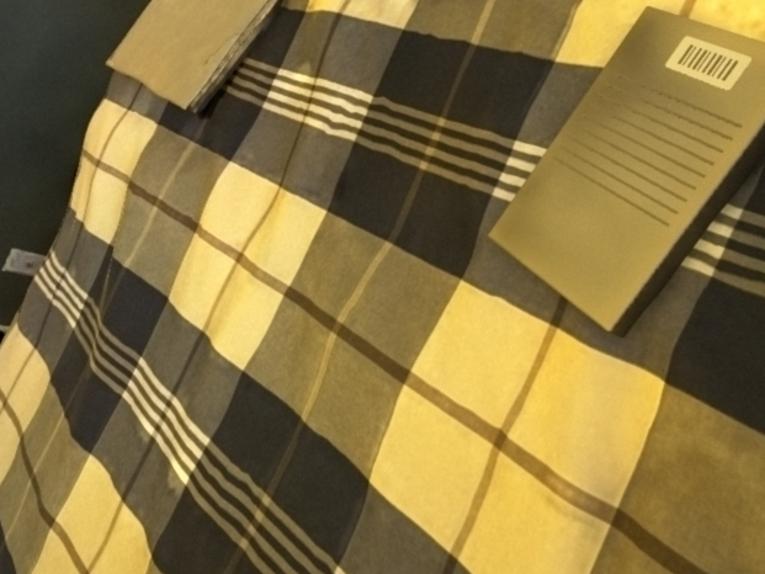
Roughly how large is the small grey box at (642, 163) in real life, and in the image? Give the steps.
Actual size ≈ 17.0 cm
Edges: (551, 286), (740, 34)
Size in the image = √((740 - 551)² + (286 - 34)²) = 315 px
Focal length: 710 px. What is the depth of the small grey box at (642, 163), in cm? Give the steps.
Distance from the camera = focal length · actual size / size in the image = 710 · 17.0 / 315 = 38.3 cm
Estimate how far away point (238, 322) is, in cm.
59.4
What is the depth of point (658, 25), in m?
0.418
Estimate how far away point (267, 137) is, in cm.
67.7
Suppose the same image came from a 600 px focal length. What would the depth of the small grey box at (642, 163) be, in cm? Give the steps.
Distance from the camera = focal length · actual size / size in the image = 600 · 17.0 / 315 = 32.4 cm
